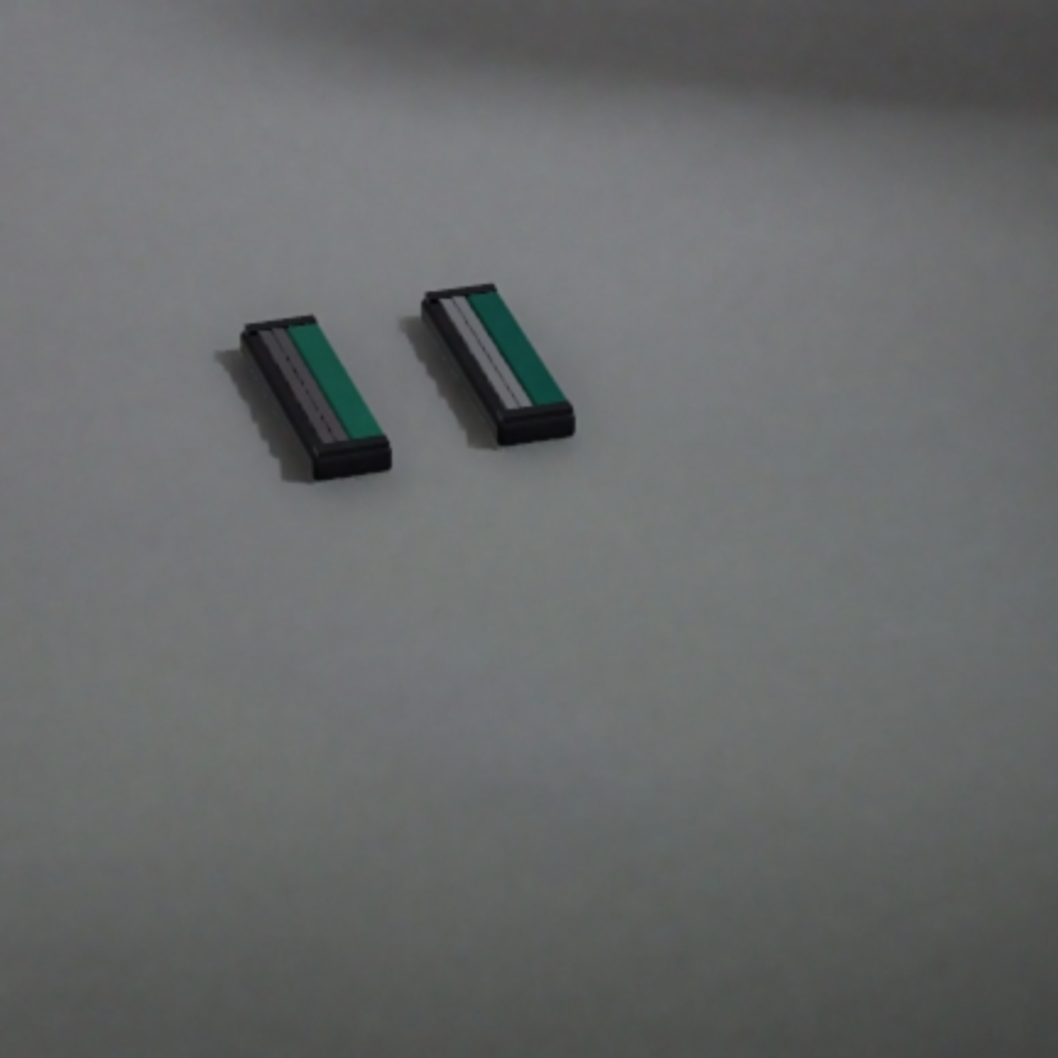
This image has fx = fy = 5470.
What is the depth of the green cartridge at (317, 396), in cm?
74.3
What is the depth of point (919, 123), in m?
0.818
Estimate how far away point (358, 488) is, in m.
0.723
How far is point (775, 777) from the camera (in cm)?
66.2
